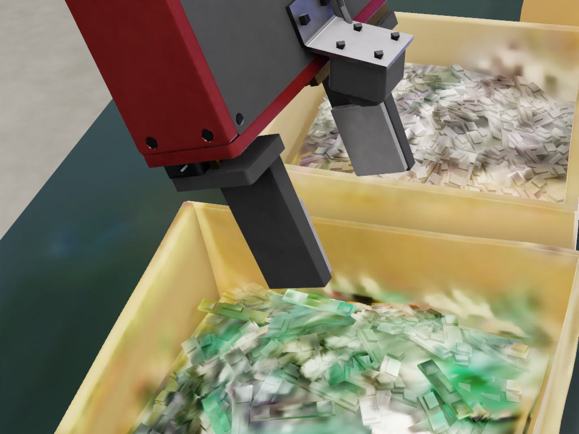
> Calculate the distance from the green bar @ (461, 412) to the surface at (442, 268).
0.100 m
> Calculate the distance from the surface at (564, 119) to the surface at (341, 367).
0.317 m
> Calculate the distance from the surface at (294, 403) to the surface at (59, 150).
1.713 m
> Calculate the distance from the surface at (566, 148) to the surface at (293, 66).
0.362 m
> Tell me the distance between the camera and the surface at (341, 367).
0.544 m
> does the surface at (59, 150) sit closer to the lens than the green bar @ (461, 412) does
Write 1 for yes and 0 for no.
0
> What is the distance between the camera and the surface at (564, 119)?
0.775 m
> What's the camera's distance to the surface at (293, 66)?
0.427 m
